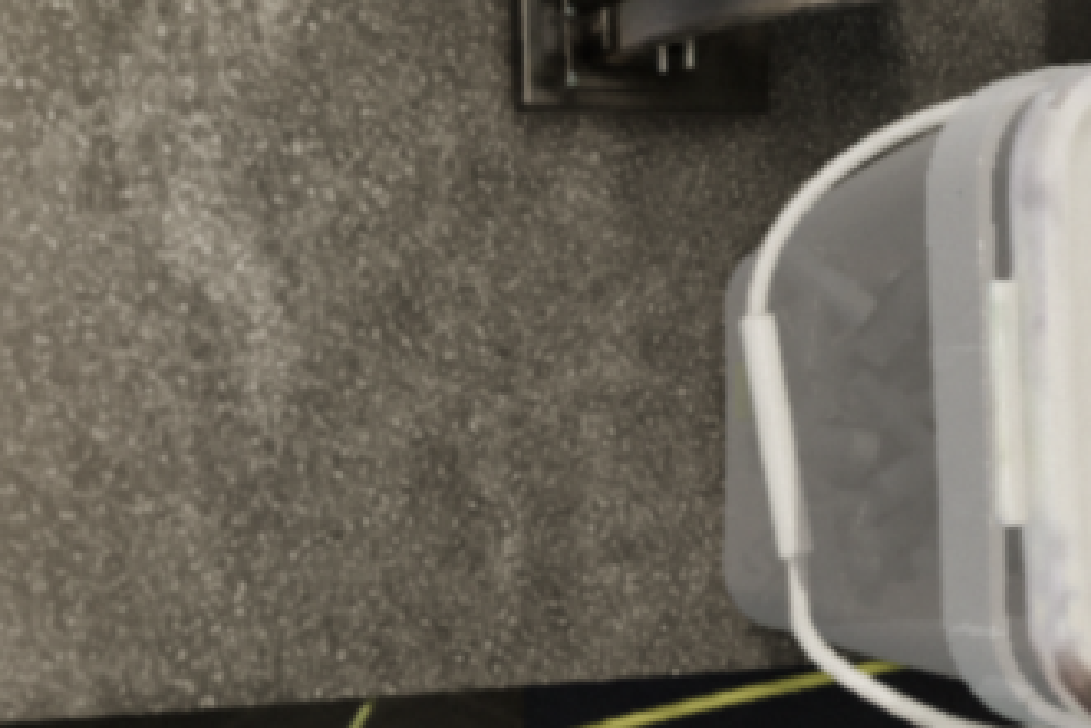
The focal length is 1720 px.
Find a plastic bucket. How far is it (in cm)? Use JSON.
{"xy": [908, 472], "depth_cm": 52.7}
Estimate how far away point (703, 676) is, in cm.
120.9
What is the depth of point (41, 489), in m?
0.561
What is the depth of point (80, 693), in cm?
56.5
